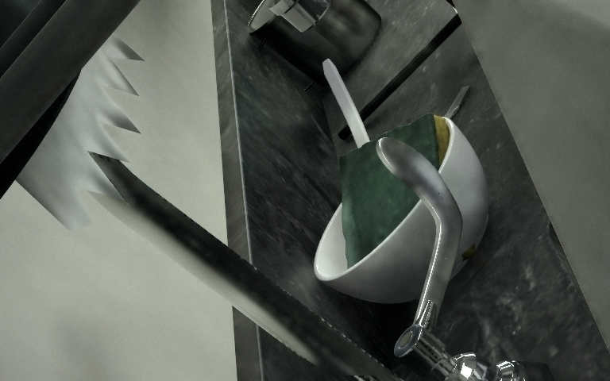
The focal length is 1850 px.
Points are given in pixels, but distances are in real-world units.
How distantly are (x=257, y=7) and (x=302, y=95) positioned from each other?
4.64 inches

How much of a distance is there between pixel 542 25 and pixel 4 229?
466mm

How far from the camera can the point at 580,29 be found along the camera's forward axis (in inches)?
14.92

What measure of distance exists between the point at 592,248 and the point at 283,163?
32.16 inches

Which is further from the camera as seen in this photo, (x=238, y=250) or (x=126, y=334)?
(x=238, y=250)

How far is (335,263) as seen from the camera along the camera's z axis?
1.07 m

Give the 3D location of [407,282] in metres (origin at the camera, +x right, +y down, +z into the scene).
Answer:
(0.056, 0.050, 1.008)

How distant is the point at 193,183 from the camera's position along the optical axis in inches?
42.68

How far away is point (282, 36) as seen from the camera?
147.1 centimetres

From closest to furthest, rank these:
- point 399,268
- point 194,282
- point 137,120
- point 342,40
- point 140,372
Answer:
point 140,372, point 194,282, point 399,268, point 137,120, point 342,40

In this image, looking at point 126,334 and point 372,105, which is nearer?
point 126,334

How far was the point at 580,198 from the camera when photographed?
39.8cm

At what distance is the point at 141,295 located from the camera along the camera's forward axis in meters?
0.87

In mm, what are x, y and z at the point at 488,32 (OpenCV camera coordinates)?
(38, -33, 385)

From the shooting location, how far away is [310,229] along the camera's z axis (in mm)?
1128

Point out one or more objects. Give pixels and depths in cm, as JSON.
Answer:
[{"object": "white utensil", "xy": [340, 92], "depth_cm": 111.8}, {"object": "faucet handle", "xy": [426, 178], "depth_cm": 89.0}, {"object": "faucet spout", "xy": [246, 288], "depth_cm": 70.8}, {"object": "long thin black rod", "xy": [399, 78], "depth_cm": 130.4}]

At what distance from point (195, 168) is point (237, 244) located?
0.11 metres

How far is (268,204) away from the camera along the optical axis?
1.10 meters
